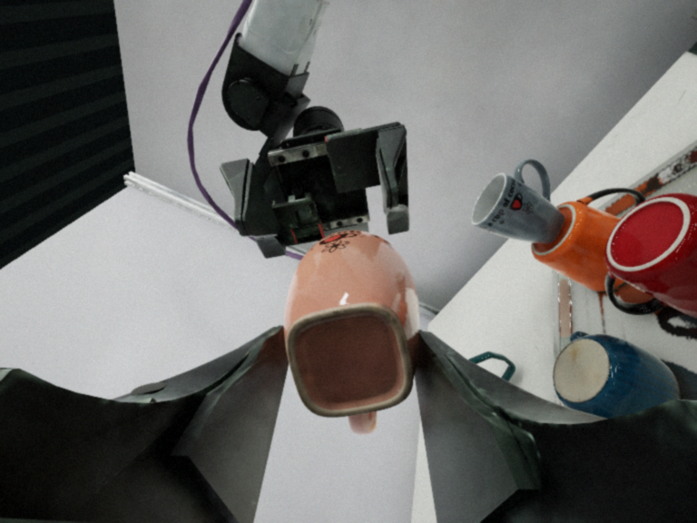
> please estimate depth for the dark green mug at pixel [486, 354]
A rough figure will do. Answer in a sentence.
The depth is 0.49 m.
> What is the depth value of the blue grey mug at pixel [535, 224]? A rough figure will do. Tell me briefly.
Somewhere near 0.39 m.
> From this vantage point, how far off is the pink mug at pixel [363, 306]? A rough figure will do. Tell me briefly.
Close to 0.11 m.
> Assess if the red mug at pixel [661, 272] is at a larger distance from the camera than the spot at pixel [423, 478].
No
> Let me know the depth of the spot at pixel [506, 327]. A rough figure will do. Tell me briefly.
Maybe 0.57 m.
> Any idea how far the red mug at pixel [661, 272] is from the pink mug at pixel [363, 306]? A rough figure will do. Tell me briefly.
approx 0.29 m
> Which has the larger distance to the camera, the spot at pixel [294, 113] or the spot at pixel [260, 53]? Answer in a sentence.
It would be the spot at pixel [294, 113].
